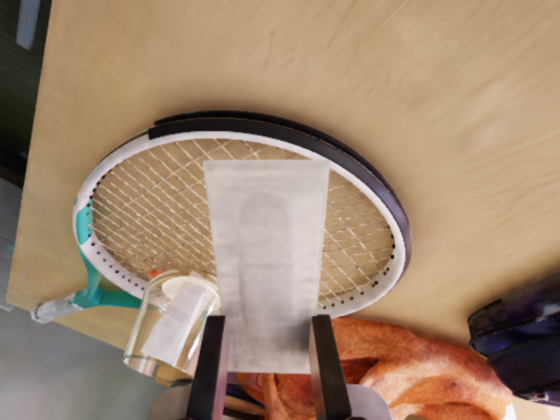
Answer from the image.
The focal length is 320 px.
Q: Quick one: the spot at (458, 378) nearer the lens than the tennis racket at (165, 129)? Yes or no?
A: no
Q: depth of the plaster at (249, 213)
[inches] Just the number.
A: 3.8
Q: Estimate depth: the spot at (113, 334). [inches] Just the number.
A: 26.7
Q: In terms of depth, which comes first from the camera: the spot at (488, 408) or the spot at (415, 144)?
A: spot at (415, 144)
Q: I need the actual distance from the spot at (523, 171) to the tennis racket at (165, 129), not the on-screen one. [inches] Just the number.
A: 8.9
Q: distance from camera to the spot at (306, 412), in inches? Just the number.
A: 13.9
